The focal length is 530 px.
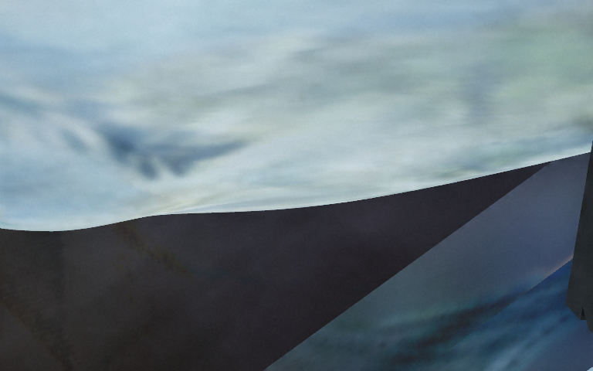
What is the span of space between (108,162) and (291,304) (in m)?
0.090

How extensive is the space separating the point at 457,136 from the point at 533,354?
0.068m

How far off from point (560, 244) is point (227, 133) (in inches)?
3.38

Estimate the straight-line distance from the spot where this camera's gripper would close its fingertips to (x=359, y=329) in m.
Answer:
0.054

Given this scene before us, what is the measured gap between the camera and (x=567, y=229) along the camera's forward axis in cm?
11.6

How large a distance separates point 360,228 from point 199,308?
0.052 meters

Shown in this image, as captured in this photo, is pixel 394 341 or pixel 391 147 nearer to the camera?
pixel 391 147

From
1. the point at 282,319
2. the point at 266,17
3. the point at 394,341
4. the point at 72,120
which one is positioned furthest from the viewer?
the point at 282,319

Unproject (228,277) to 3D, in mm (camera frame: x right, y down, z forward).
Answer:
(-20, 27, 153)

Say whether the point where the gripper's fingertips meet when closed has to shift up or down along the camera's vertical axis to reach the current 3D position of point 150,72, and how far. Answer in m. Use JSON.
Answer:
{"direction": "up", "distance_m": 0.017}

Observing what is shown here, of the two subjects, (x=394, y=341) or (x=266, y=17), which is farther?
(x=394, y=341)

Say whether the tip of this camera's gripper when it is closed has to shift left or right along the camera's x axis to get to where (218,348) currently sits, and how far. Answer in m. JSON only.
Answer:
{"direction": "left", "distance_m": 0.021}

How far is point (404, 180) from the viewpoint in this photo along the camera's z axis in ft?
0.286

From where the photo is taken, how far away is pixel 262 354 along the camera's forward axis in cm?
14.7

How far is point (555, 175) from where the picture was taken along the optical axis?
11.9 cm

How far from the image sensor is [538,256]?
11.5cm

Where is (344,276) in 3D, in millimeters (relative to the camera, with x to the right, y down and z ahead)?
(14, 26, 149)

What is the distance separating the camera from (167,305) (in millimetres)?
153

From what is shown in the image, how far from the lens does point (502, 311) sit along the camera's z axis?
0.371ft

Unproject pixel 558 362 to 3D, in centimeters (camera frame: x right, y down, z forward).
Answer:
(5.4, 3.7, 11.0)

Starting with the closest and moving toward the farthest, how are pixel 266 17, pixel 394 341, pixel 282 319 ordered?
1. pixel 266 17
2. pixel 394 341
3. pixel 282 319

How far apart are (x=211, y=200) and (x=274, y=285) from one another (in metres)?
0.065

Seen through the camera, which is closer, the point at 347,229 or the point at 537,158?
the point at 537,158

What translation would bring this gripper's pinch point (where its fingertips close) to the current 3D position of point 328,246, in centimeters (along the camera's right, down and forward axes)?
(1.0, 1.0, 8.2)

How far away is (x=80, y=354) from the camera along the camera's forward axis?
0.500ft

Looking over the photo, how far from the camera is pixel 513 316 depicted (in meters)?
0.113

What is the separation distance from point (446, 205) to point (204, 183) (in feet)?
0.303
